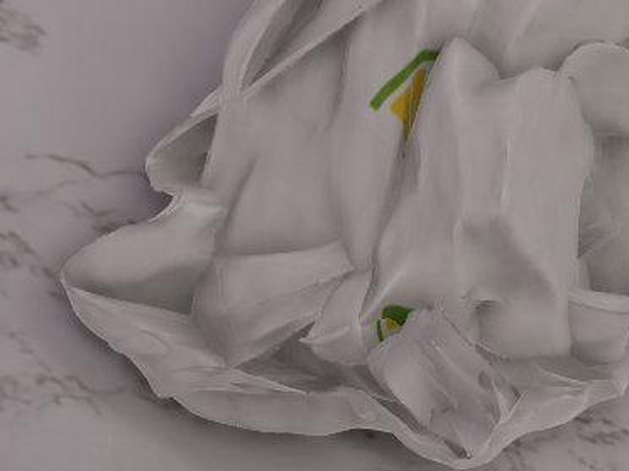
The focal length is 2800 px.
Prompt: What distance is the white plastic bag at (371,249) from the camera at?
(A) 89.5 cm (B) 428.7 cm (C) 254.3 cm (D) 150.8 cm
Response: A

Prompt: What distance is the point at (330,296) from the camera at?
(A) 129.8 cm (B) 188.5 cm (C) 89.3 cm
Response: C

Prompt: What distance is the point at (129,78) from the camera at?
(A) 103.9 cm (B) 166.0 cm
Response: A

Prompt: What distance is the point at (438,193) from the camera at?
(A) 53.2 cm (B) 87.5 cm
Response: B

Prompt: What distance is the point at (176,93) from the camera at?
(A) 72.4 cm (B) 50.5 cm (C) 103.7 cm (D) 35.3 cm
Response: C

